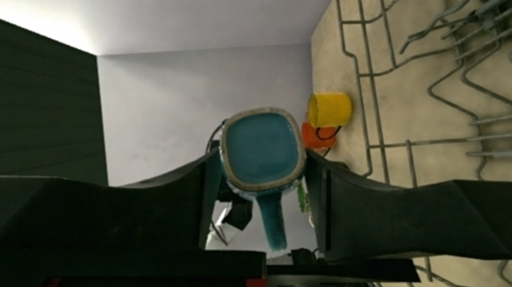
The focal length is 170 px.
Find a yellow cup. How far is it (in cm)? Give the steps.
Pixel: (340, 106)
Endpoints: (329, 92), (329, 138)
Span in the image = 138 - 92 = 46 px
Real span ≈ 11.8 cm
Depth = focal length · real span / span in the image = 170 · 11.8 / 46 = 43.6 cm
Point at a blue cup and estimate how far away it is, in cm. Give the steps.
Pixel: (247, 136)
Endpoints: (230, 187), (304, 172)
Span in the image = √((304 - 230)² + (187 - 172)²) = 76 px
Real span ≈ 4.8 cm
Depth = focal length · real span / span in the image = 170 · 4.8 / 76 = 10.7 cm
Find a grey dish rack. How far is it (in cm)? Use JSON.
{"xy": [491, 5], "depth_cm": 14.7}
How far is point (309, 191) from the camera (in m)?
0.12
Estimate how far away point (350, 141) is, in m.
0.43
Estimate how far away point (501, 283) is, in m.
0.16
